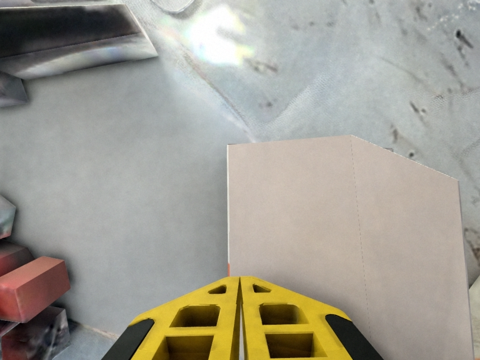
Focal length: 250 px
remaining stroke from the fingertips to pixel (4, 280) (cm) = 4.4
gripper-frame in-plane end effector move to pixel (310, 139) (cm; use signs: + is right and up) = (2.3, 5.3)
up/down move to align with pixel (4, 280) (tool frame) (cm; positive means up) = -3.7
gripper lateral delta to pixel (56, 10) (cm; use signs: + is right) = -10.4
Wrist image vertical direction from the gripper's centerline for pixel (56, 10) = up
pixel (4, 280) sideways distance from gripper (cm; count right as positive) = -13.6
